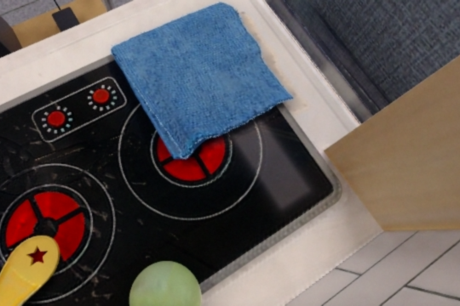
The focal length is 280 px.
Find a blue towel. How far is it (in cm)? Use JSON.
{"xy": [191, 72], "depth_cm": 22.6}
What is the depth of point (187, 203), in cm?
20.4
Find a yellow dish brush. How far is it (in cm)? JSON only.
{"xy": [17, 274], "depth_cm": 18.0}
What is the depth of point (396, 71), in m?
0.276
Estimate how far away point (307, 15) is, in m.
0.342
